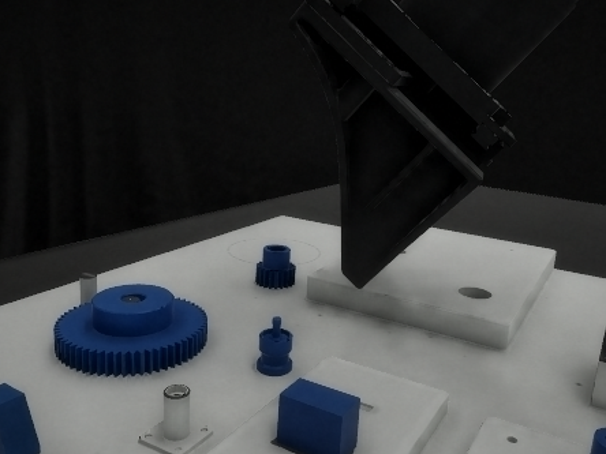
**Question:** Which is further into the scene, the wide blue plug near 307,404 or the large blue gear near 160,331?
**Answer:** The large blue gear

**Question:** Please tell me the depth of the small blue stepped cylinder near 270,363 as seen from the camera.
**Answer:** Approx. 23.8cm

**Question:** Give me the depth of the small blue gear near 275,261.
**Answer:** Approx. 33.1cm

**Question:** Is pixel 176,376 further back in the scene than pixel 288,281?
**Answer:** No

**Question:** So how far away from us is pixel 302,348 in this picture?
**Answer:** Approx. 26.3cm

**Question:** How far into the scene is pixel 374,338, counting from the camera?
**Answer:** Approx. 27.6cm

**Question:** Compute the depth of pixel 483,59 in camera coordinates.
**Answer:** Approx. 23.9cm

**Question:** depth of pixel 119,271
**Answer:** Approx. 34.6cm

